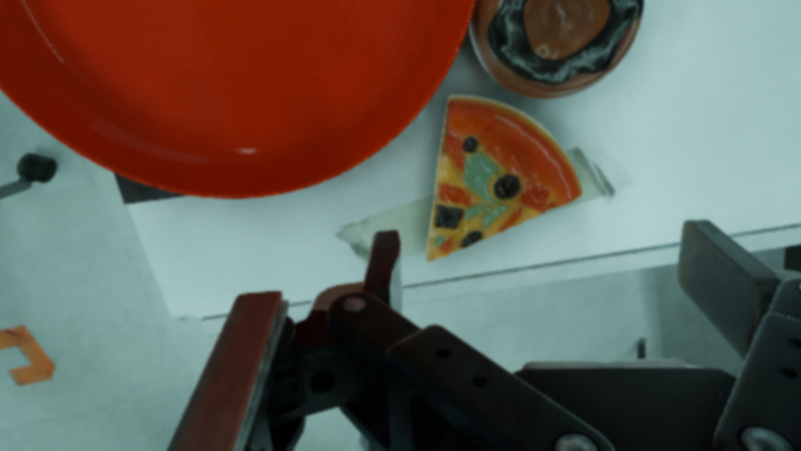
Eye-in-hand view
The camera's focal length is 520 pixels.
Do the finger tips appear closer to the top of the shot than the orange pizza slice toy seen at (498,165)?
No.
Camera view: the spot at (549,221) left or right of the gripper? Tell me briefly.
Looks like right.
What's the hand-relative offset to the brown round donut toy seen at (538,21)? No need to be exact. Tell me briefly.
Head 0 inches right, 3 inches up and 1 inch forward.
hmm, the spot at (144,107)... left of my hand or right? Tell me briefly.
Easy: left.
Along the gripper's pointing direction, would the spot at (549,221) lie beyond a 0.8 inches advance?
yes
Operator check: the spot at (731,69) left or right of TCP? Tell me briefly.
Going by the photo, right.
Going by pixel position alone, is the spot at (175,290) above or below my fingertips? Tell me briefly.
The spot at (175,290) appears below the fingertips in the frame.
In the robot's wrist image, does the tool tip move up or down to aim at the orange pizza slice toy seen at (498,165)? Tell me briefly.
Up.
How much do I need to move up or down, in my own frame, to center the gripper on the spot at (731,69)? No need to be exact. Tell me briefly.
Just 2 inches up.
